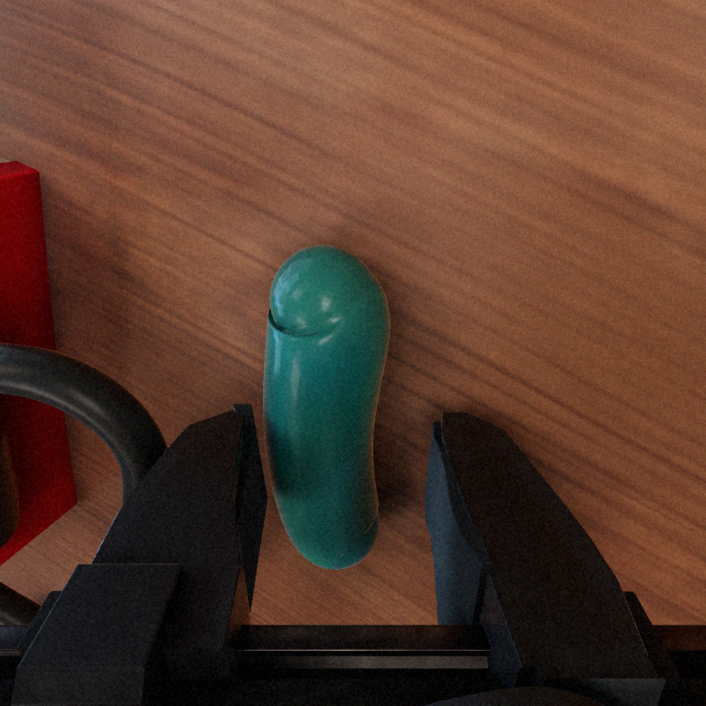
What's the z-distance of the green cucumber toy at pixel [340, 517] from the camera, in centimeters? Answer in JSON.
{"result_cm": 10.1}
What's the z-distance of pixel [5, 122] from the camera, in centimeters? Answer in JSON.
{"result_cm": 11.5}
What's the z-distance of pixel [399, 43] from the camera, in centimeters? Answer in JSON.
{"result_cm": 7.6}
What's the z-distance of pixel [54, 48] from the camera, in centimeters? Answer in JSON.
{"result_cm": 10.1}
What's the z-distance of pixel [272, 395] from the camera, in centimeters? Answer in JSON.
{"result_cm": 8.9}
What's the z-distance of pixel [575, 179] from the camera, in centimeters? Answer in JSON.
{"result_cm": 7.5}
